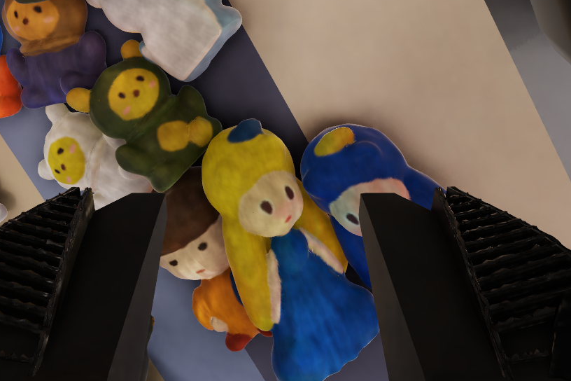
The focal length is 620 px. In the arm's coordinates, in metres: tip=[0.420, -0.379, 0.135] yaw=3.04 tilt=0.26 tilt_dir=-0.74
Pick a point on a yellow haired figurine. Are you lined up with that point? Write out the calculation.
Yellow haired figurine: at (291, 251)
Spot straight below the gripper: (303, 107)
Error right in the image ≈ 0.001 m
Error up in the image ≈ -0.046 m
Image right, in the arm's axes = (cos(yaw), sin(yaw)) = (cos(3.04), sin(3.04)) = (-0.995, 0.101)
Image up, in the arm's axes = (-sin(yaw), cos(yaw)) = (-0.101, -0.995)
Move = error right · image right + error up · image up = 0.001 · (-0.995, 0.101) + (-0.046) · (-0.101, -0.995) = (0.004, 0.046) m
Target = tip + move = (0.420, -0.379) + (0.004, 0.046) = (0.424, -0.333) m
Distance to move = √(0.004² + 0.046²) = 0.046 m
Lined up (within 0.02 m)? 0.046 ≥ 0.02, so no
